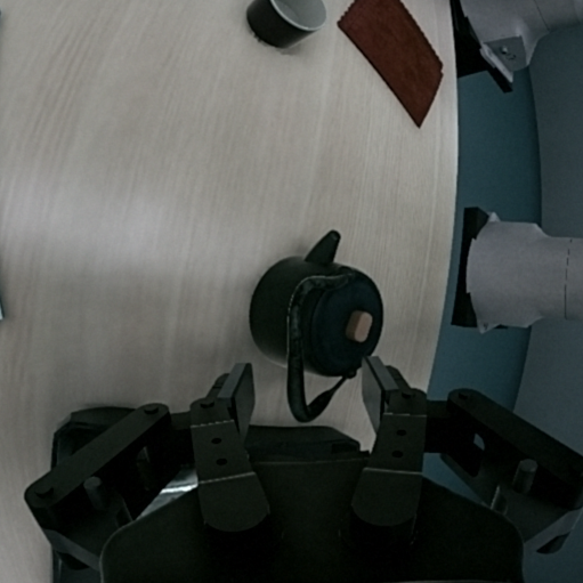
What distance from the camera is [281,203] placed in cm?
26.4

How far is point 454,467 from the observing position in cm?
9.2

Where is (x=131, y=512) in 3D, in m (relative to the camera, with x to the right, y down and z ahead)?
(-0.046, 0.065, 0.077)

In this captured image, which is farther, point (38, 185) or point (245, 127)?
point (245, 127)

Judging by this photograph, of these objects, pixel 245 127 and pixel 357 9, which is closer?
pixel 245 127

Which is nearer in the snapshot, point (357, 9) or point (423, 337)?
point (357, 9)

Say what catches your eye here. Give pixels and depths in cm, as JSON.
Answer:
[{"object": "black teapot", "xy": [335, 312], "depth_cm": 22.2}]

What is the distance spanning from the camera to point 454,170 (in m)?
0.418

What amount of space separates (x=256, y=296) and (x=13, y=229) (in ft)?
0.575

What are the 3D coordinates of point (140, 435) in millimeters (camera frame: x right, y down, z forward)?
(-43, 42, 87)

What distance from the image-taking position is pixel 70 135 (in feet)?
0.551

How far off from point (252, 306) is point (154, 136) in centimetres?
14.1

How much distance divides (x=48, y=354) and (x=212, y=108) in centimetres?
20.5

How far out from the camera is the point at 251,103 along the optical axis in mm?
238

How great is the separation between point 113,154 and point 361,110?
0.239 meters

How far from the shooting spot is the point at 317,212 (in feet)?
0.939

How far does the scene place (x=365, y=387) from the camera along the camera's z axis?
14.1 cm

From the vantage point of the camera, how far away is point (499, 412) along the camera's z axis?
84 mm
